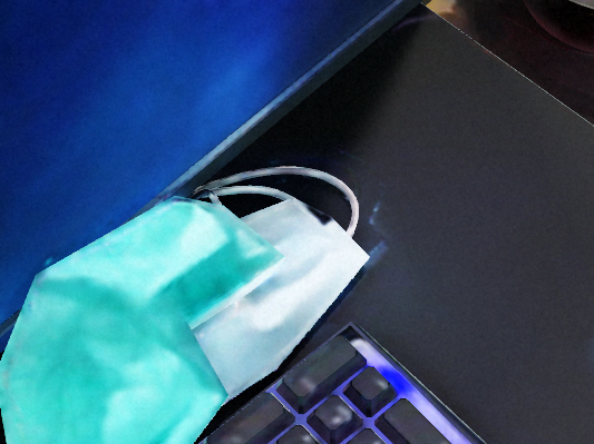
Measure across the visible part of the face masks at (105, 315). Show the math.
True size ≈ 7.8 cm
Edges: (31, 285), (207, 357)
Size in pixels = sqrt((207 - 31)^2 + (357 - 285)^2) = 190 px
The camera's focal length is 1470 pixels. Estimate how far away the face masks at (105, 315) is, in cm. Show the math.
Distance from the camera = focal length * true size / size in pixels = 1470 * 7.8 / 190 = 60.3 cm
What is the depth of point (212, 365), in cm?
60.9
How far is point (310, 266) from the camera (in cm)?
63.2
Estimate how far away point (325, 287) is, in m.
0.631
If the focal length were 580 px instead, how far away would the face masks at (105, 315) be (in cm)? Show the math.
Distance from the camera = focal length * true size / size in pixels = 580 * 7.8 / 190 = 23.8 cm
